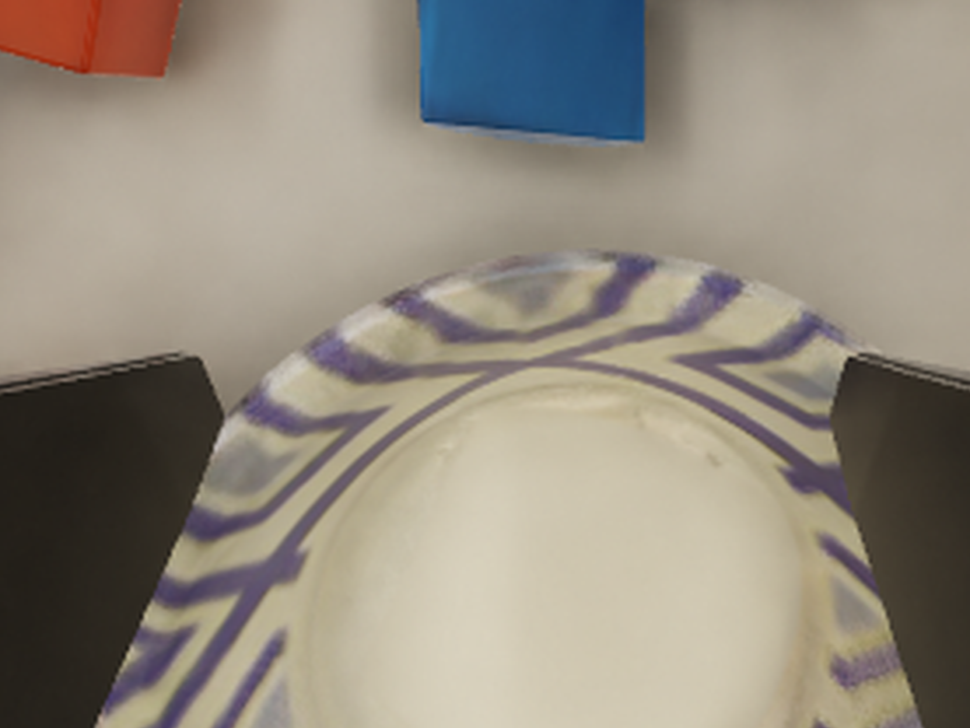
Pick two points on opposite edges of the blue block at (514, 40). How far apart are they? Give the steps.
Real span ≈ 3.7 cm
Edges: (421, 40), (644, 40)
Span in the image = 644 − 421 = 223 px
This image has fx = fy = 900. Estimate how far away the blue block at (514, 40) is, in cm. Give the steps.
Distance = focal length × real span / span in the image = 900 × 3.7 / 223 = 14.9 cm
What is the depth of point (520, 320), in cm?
13.3
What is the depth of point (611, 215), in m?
0.171
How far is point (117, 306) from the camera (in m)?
0.165
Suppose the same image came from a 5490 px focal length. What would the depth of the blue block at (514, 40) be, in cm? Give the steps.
Distance = focal length × real span / span in the image = 5490 × 3.7 / 223 = 91.1 cm
